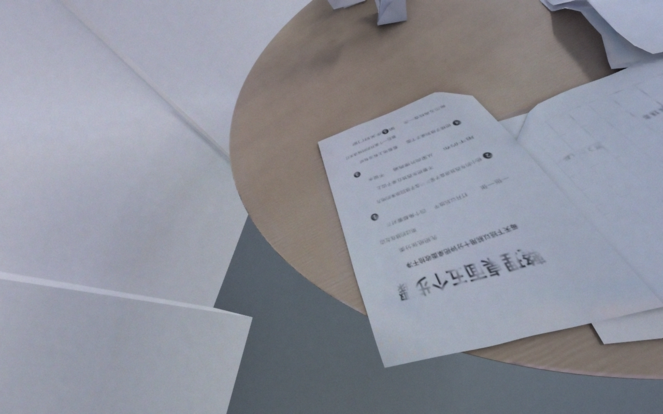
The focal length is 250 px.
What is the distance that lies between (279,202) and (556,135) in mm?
315

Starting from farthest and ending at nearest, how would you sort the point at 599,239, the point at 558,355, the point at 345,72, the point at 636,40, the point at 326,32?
the point at 326,32 > the point at 345,72 > the point at 636,40 > the point at 599,239 > the point at 558,355

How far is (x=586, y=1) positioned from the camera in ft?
1.039

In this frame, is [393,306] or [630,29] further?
[630,29]

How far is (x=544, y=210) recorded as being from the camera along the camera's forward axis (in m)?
0.225

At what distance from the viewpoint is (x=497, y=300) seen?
0.205 m

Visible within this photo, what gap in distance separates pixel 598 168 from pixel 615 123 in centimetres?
5.6

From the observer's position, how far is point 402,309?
0.741 feet

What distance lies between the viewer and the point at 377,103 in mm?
361

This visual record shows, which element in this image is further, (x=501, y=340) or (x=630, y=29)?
(x=630, y=29)

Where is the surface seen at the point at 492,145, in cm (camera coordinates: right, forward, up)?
(17.5, 27.0, 6.7)

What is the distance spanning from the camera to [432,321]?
8.41 inches

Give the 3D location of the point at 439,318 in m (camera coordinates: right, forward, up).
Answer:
(0.093, 0.213, -0.095)

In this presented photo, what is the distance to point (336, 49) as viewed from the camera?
1.507 feet

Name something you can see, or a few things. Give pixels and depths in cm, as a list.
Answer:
- white printed instruction sheet (493, 224): 23.5 cm

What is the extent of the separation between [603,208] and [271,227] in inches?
12.90

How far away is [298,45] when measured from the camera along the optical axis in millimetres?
513

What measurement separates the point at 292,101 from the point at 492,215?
349 mm
